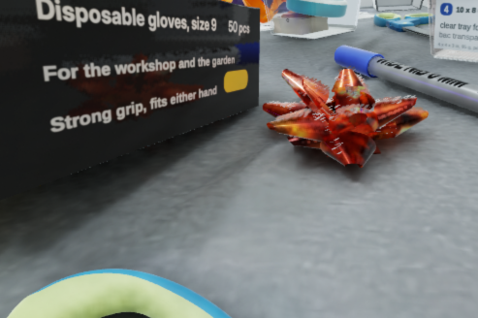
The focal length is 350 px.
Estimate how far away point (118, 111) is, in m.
0.107
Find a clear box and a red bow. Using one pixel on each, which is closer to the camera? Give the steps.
Clear box: pixel (318, 8), depth ~ 39.0 cm
Red bow: pixel (338, 135), depth ~ 13.0 cm
Comparison: 13.0 < 39.0
Closer: red bow
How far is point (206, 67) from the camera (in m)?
0.148
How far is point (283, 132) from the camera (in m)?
0.124
